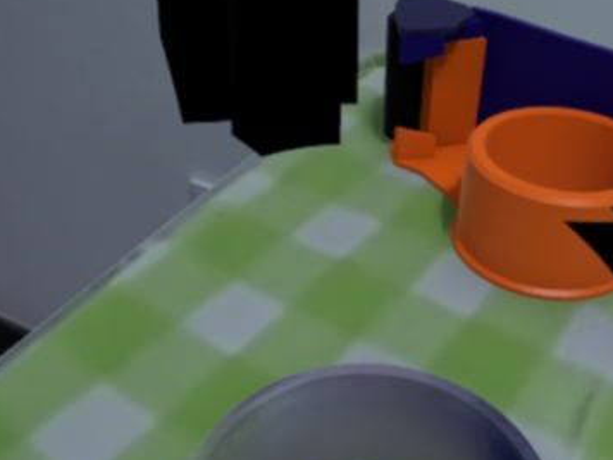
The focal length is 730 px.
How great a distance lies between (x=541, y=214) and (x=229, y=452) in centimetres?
14.0

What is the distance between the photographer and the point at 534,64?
0.32 meters

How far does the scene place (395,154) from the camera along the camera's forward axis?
350mm

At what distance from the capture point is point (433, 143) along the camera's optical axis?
34.6 cm

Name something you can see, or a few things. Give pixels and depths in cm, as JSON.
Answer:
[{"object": "tape roll", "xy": [290, 438], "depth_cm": 19.3}]

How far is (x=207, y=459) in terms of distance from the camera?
0.543 ft

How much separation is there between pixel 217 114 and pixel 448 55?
330mm

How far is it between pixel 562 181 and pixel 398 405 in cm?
16.6

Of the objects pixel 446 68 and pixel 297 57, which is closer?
pixel 297 57

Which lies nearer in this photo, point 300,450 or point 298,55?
point 298,55

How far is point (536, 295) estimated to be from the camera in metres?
0.27

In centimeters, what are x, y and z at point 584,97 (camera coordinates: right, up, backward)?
(11.7, 5.6, -30.8)

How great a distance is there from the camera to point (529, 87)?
12.86 inches

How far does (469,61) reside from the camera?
0.34m

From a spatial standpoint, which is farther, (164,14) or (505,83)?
(505,83)

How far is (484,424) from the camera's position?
174 millimetres

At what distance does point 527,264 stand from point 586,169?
66mm

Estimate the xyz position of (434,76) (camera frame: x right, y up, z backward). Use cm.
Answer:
(5.9, 6.9, -33.7)
